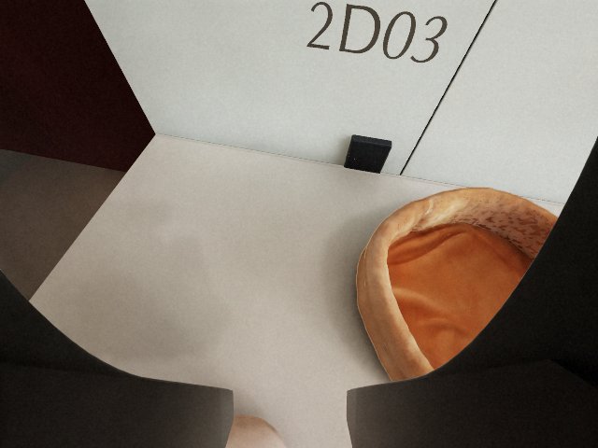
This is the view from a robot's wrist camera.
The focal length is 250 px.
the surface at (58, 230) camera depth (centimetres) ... 114
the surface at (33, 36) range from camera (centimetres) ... 80
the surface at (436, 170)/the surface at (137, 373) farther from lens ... surface at (436, 170)
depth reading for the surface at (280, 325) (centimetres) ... 25
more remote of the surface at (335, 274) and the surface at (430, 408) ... surface at (335, 274)
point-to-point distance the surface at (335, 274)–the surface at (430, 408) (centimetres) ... 24
